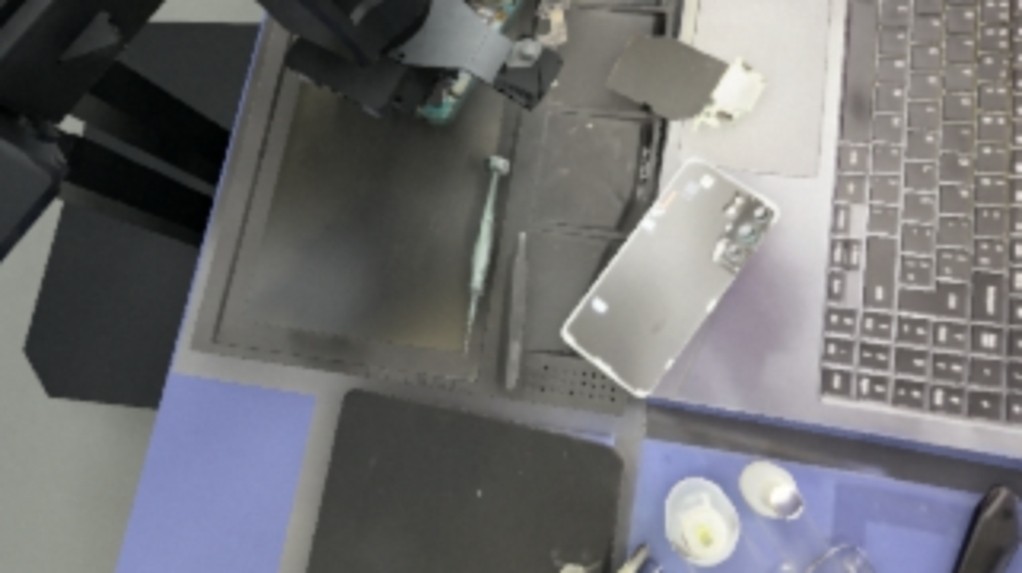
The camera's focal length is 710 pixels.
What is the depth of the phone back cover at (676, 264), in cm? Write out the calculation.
True size ≈ 14.3 cm
Edges: (600, 368), (739, 181)
Apparent size = √((739 − 600)² + (368 − 181)²) = 233 px
Distance from the camera = focal length × true size ÷ apparent size = 710 × 14.3 ÷ 233 = 43.6 cm
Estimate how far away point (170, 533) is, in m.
0.45
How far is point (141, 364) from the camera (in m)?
1.02
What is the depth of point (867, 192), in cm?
42.4
